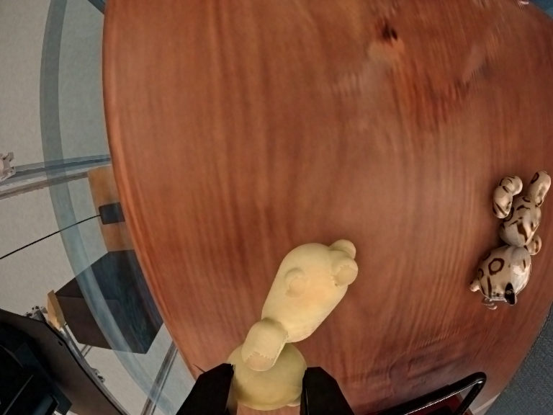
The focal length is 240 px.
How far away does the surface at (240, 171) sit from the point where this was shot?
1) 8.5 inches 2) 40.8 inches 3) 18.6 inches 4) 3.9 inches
4
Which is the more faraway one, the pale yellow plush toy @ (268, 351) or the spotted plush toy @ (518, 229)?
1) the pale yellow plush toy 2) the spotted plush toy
2
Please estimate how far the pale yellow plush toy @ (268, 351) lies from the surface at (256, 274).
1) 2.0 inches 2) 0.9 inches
1
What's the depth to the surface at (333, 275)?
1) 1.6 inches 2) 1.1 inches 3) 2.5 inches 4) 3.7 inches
3
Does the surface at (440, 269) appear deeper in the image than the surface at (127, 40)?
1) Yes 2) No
1
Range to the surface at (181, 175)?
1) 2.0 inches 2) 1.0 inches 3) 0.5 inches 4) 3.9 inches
4
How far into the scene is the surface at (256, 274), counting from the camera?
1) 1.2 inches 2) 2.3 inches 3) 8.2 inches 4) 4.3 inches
4
